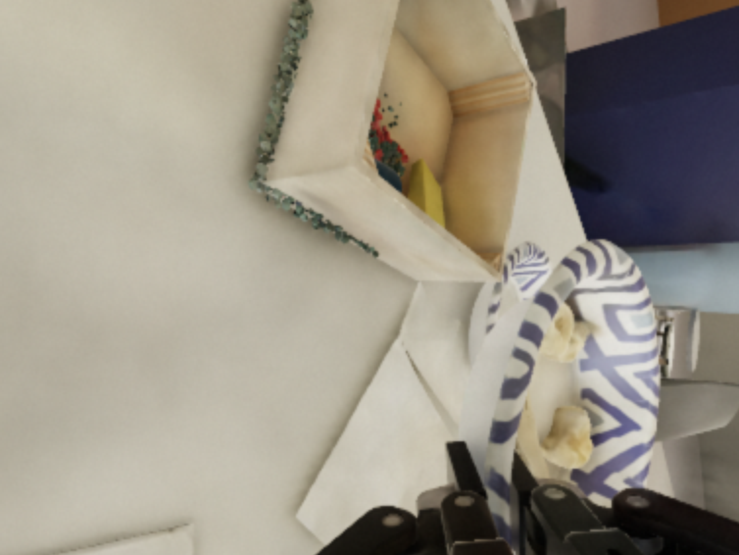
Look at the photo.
Is the wooden box at (367, 73) at less than 0.09 m from the camera? Reply YES or NO.
Answer:
NO.
closest to cam between the surface at (540, 191) and the surface at (524, 120)?
Answer:
The surface at (524, 120) sits closer.
What's the camera depth reading for the surface at (520, 520)? A rough figure will do.
Answer:
Around 0.12 m.
Figure out the depth difference between the surface at (451, 8) and the closer surface at (24, 277)
A rough figure will do.
Answer:
It's 0.10 m farther away.
If I'm looking through this camera, how far away is the surface at (461, 518)? A rough figure will do.
Answer:
Somewhere near 0.10 m.
What depth does the camera see the surface at (71, 73) at? A rough figure will do.
Answer:
Close to 0.17 m.
